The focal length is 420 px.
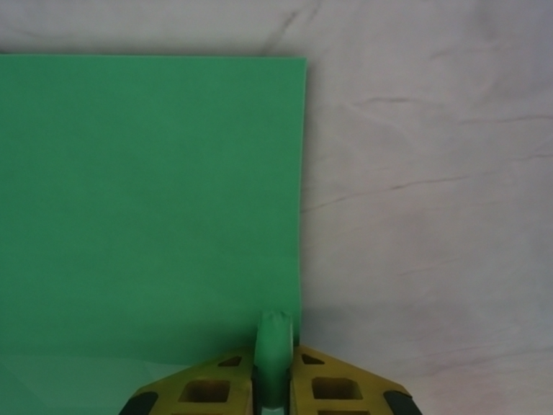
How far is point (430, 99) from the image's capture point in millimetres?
80

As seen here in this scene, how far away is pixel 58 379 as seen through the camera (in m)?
0.145

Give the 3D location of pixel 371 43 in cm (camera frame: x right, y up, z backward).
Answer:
(1.6, 2.8, -7.2)

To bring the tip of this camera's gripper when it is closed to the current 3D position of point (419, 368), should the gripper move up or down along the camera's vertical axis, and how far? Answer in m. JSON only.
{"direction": "down", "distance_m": 0.020}

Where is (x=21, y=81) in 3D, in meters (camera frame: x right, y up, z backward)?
(-0.043, 0.021, -0.070)

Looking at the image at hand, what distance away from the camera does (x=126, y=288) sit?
0.108 metres

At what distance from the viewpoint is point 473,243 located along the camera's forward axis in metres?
0.112

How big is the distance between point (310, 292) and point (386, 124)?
2.35 inches

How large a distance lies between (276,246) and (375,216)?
26 millimetres

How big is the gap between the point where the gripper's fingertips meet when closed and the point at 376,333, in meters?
0.040

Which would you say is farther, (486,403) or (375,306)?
(486,403)

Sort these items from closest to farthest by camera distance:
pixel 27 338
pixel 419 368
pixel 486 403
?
pixel 27 338
pixel 419 368
pixel 486 403

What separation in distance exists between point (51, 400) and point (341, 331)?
0.382 feet

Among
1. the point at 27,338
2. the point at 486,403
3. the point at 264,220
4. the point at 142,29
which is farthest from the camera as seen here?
the point at 486,403

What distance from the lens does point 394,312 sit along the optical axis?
134mm

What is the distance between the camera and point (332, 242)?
4.27 inches

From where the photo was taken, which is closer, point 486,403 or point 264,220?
point 264,220

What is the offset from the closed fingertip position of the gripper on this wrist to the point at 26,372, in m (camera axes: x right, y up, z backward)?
(-0.084, -0.013, -0.018)

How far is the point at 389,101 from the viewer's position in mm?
80

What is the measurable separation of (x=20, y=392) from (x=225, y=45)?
0.153 meters

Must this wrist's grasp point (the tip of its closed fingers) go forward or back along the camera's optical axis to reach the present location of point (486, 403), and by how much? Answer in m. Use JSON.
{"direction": "forward", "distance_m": 0.071}

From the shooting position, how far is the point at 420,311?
134mm

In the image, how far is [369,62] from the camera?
0.244 ft

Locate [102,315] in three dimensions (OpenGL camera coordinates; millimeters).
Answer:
(-48, -30, -115)

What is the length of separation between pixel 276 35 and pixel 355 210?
4.6 cm

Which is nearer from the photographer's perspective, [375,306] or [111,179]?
[111,179]

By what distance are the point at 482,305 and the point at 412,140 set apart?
0.247 feet
